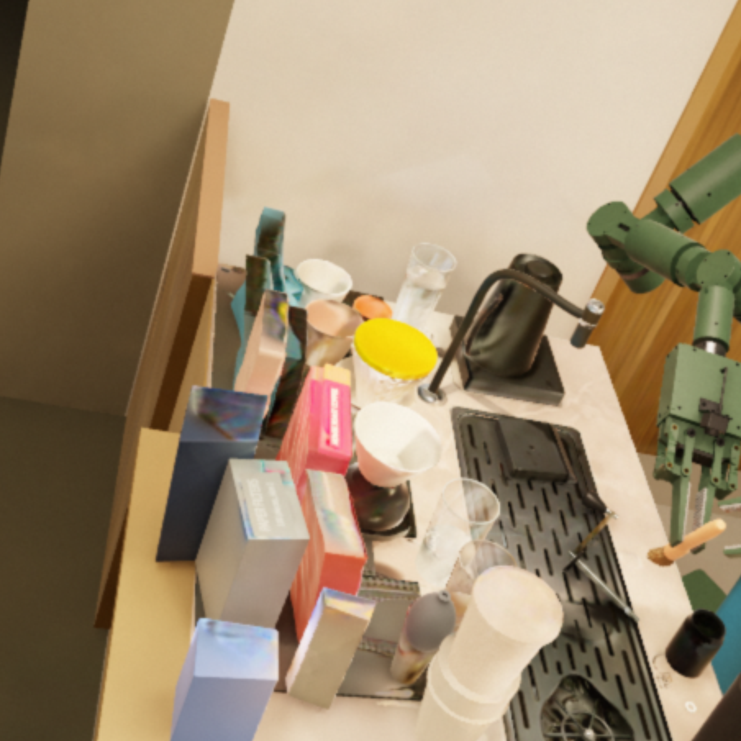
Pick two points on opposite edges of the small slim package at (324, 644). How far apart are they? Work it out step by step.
Actual span: about 5.3 cm
Edge pixels: (303, 636), (353, 657)
Span in the image = sqrt((353 - 303)^2 + (657 - 636)^2) = 54 px
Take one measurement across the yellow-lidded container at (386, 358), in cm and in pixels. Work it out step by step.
Actual span: about 10.2 cm
Edge pixels: (354, 364), (437, 355)
Span in the image = sqrt((437 - 354)^2 + (364 - 355)^2) = 83 px
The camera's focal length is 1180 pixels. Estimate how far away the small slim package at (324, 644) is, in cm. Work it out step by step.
Depth = focal length * actual span / span in the image = 1180 * 5.3 / 54 = 115.8 cm
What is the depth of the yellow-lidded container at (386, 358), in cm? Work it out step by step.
Depth = focal length * actual span / span in the image = 1180 * 10.2 / 83 = 145.0 cm
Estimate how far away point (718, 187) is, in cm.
169.2
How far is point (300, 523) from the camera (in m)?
1.133
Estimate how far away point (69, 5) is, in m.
2.028
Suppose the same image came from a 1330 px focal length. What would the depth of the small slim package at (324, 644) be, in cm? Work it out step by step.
Depth = focal length * actual span / span in the image = 1330 * 5.3 / 54 = 130.5 cm
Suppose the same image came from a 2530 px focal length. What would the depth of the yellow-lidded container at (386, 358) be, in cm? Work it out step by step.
Depth = focal length * actual span / span in the image = 2530 * 10.2 / 83 = 310.9 cm
